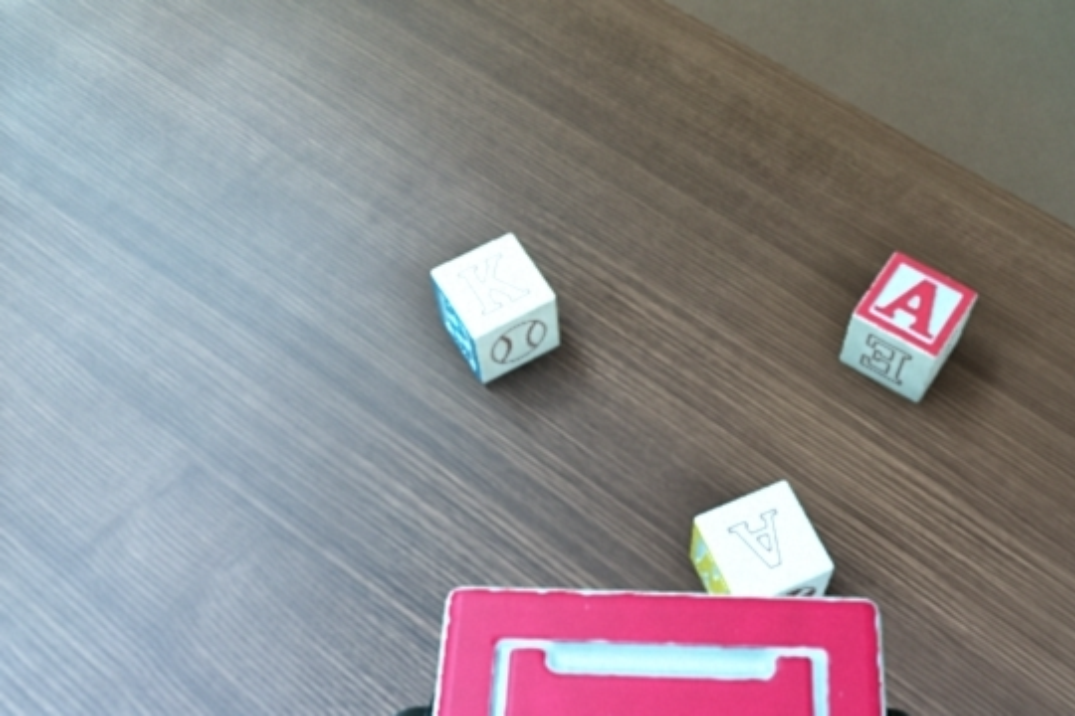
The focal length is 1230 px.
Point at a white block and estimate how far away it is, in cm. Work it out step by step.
Position in the image: (516, 311)
Opposite edges: (470, 252), (526, 361)
Size in pixels = sqrt((526 - 470)^2 + (361 - 252)^2) = 123 px
Real size ≈ 4.1 cm
Distance from the camera = focal length * real size / size in pixels = 1230 * 4.1 / 123 = 41.0 cm
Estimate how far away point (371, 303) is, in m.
0.430
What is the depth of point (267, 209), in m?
0.451
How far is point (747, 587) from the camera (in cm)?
34.5
